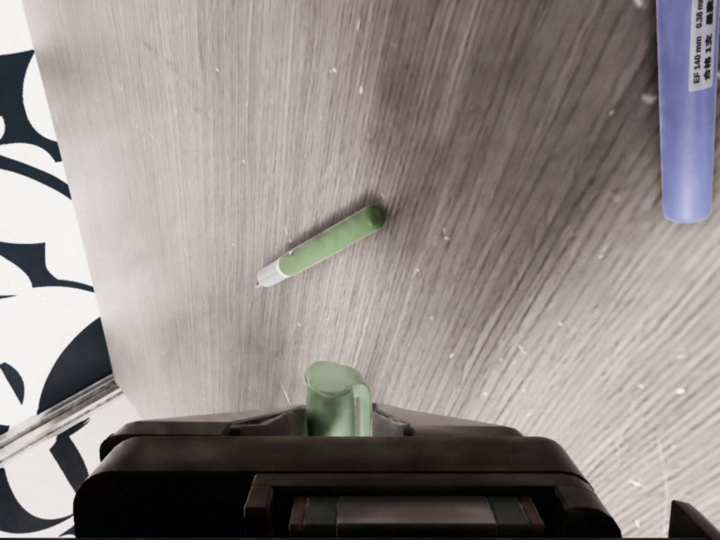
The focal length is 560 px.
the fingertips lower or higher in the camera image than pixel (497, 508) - higher
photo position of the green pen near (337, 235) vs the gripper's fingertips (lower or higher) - higher
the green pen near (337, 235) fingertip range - 9 centimetres
